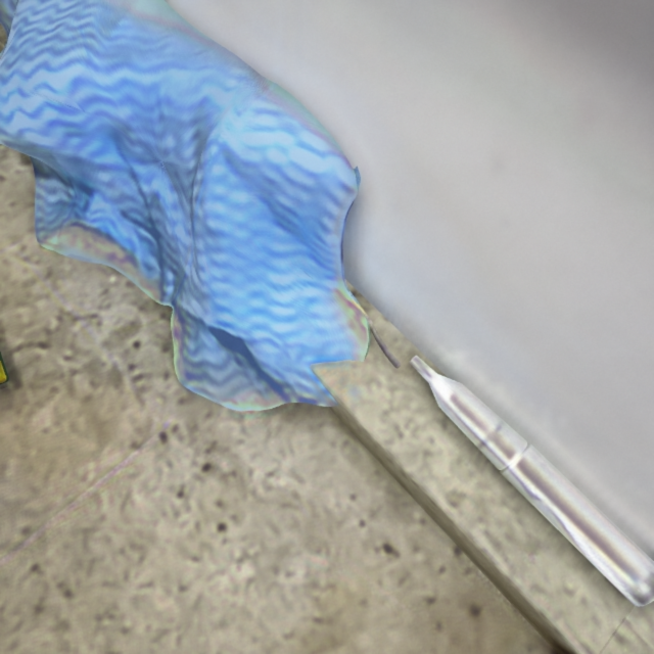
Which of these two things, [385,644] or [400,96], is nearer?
[400,96]

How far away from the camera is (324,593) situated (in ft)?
0.68

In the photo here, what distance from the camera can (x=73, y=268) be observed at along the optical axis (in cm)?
25.1

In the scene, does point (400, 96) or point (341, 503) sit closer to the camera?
point (400, 96)

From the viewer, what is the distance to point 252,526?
21.3 cm

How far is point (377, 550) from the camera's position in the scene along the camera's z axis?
213mm

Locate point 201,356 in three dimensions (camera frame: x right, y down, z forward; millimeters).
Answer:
(-52, 12, 230)

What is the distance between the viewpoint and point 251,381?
228mm

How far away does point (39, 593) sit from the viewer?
19.9 cm

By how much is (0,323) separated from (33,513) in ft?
0.27

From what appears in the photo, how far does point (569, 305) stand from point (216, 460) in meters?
0.15

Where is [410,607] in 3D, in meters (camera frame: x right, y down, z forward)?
(0.031, 0.105, 0.206)

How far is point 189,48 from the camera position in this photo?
196mm

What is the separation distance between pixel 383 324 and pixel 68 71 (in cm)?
15.0

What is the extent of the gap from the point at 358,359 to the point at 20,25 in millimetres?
187

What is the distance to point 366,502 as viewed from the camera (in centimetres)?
22.0

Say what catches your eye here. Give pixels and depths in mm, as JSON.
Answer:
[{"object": "blue cleaning cloth", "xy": [187, 190], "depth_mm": 206}, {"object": "slim silvery cylinder", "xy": [625, 565], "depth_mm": 183}]
